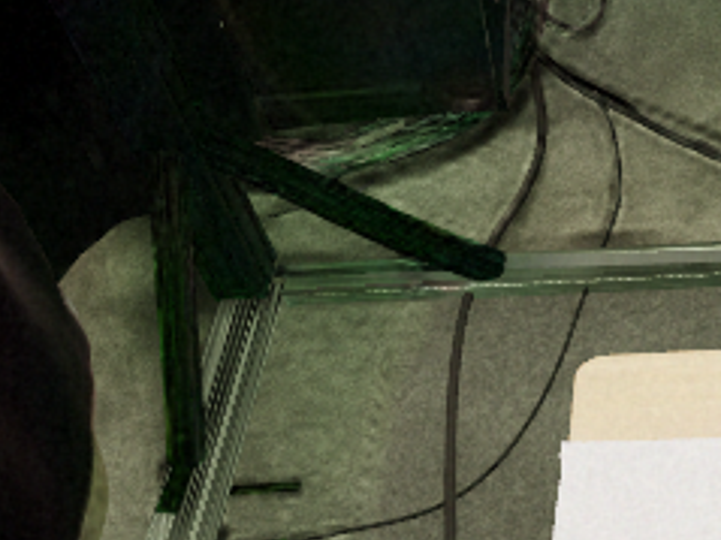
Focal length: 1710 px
> How much distance separates the camera from point (408, 481)?
7.2 feet
> Taking depth into account, what's the distance between point (659, 514) and point (408, 481)?
3.0 feet
> Point (659, 514) — depth?
4.3 feet
> Is the distance from the camera to point (472, 92) greater than the distance to point (653, 402)? Return a boolean.
true
> Tell me how far into the scene point (16, 19) sits, measured from the camera.
7.3 feet
> Tell me how far it is between point (16, 19) and point (254, 493).
2.2 feet
